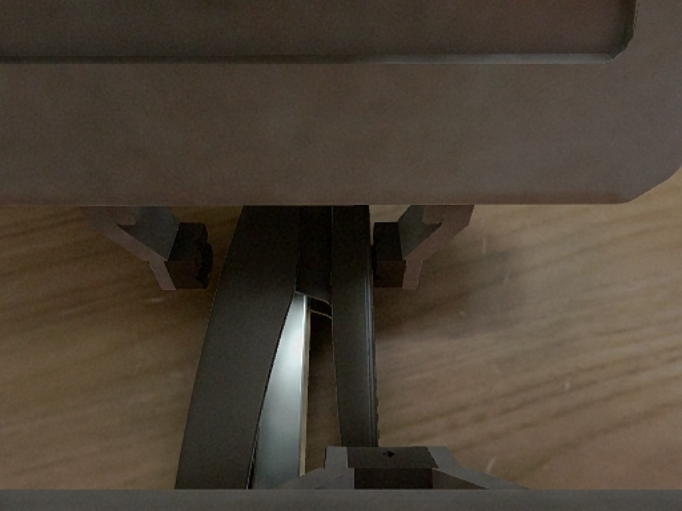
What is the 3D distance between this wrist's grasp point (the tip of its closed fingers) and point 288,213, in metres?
0.09

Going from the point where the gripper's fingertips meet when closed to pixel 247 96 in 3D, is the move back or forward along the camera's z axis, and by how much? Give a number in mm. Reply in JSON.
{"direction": "back", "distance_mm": 19}

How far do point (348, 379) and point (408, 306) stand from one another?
55mm

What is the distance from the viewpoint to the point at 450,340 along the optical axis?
175mm

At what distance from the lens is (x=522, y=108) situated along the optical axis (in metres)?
0.10

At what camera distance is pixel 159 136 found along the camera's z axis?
0.332 ft

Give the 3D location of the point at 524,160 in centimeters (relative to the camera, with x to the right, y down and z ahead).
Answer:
(4.2, -2.2, 10.7)

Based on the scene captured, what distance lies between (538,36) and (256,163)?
64 millimetres

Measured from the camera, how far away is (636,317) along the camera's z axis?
17.9 cm

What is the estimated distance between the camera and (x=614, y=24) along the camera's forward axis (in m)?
0.09

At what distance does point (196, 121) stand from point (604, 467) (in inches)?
6.72

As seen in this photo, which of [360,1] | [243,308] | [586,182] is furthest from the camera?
[243,308]

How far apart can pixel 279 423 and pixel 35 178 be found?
9.2 centimetres

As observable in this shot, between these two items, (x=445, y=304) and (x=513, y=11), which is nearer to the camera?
(x=513, y=11)

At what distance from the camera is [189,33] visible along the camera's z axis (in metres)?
0.09

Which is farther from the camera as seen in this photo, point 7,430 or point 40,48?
point 7,430

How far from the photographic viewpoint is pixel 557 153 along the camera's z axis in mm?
106

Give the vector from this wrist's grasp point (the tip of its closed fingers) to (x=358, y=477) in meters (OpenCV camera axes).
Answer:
(-0.007, -0.009, -0.018)

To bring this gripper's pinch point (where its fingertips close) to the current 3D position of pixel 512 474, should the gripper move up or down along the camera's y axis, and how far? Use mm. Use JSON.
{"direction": "down", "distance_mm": 21}

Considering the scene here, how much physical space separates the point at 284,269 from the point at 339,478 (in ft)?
0.24

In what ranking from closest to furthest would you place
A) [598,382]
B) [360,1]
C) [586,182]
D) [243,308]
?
[360,1], [586,182], [243,308], [598,382]

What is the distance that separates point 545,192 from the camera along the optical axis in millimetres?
114

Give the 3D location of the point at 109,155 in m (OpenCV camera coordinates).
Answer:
(-0.052, -0.023, 0.105)

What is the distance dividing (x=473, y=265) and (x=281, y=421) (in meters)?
0.10

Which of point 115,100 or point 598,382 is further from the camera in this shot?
point 598,382

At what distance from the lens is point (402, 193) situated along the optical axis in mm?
114

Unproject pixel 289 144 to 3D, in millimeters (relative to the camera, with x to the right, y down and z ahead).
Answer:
(-11, -25, 103)
